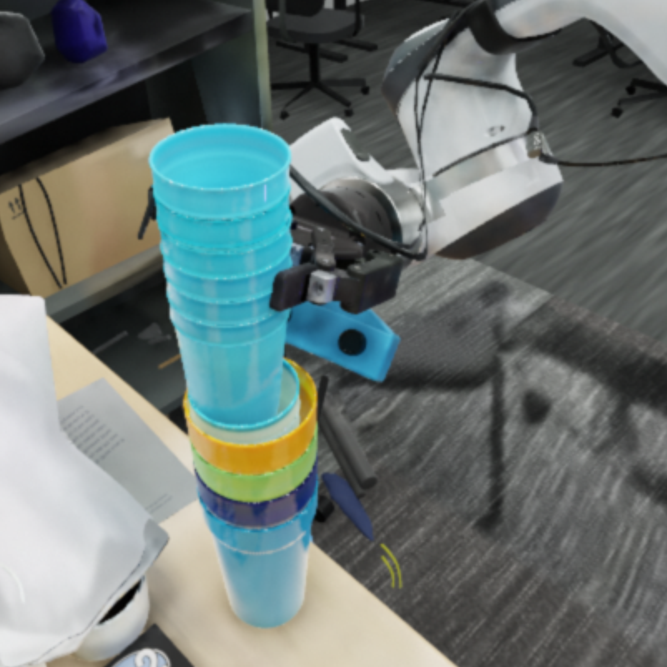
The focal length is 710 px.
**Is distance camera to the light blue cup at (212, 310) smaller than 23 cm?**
no

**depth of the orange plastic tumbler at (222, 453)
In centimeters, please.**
I'd estimate 44.5 cm.

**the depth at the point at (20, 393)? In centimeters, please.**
63.5 cm.

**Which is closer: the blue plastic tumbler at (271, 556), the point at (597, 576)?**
the blue plastic tumbler at (271, 556)

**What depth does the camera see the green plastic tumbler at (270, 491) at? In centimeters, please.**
Around 46.7 cm.

